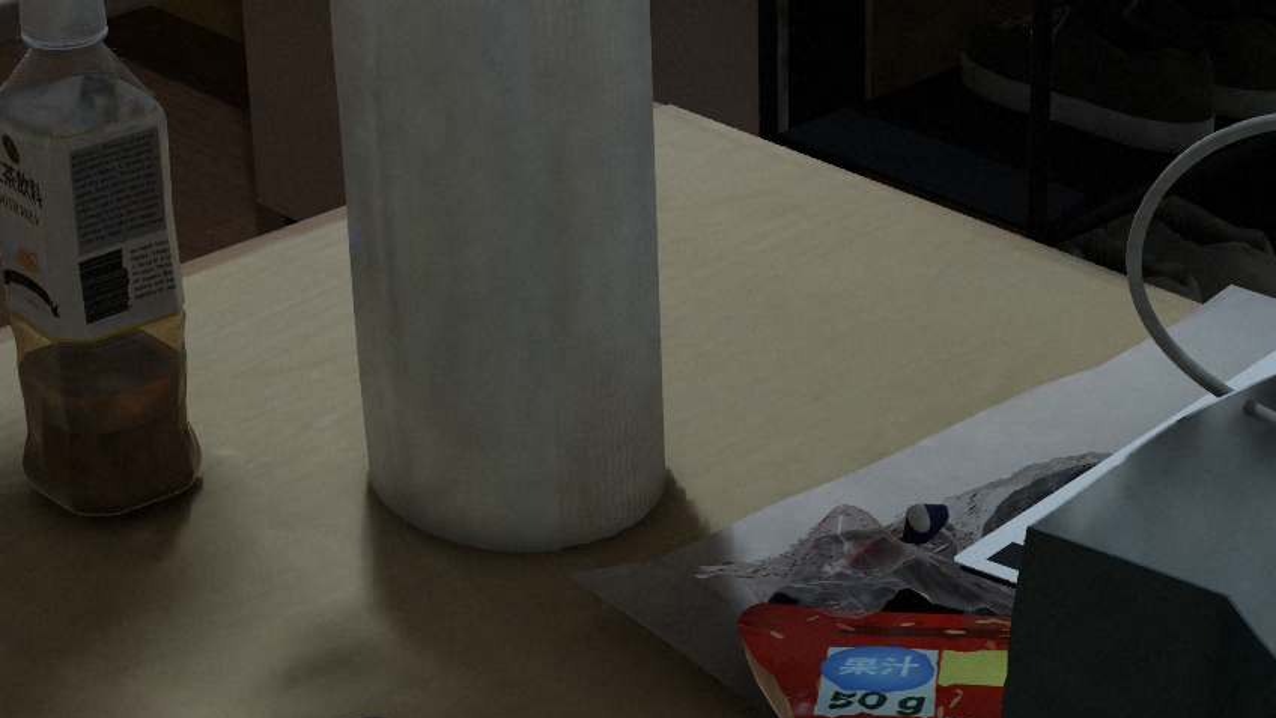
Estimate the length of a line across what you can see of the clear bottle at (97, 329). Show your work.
Real span: about 19.0 cm
Edges: (68, 40), (117, 514)
Span in the image = sqrt((117 - 68)^2 + (514 - 40)^2) = 477 px
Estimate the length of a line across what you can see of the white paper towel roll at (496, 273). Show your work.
Real span: about 12.0 cm
Edges: (352, 279), (658, 268)
Span in the image = sqrt((658 - 352)^2 + (279 - 268)^2) = 306 px
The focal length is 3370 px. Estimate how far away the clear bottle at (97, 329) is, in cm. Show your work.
Depth = focal length * real span / span in the image = 3370 * 19.0 / 477 = 134.2 cm
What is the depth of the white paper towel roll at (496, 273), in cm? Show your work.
Depth = focal length * real span / span in the image = 3370 * 12.0 / 306 = 132.2 cm
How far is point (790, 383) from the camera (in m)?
1.45
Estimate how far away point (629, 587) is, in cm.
124.8
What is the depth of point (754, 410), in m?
1.42
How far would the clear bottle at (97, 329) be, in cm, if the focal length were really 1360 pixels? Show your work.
Depth = focal length * real span / span in the image = 1360 * 19.0 / 477 = 54.2 cm
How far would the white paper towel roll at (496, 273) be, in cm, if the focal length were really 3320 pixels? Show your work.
Depth = focal length * real span / span in the image = 3320 * 12.0 / 306 = 130.2 cm
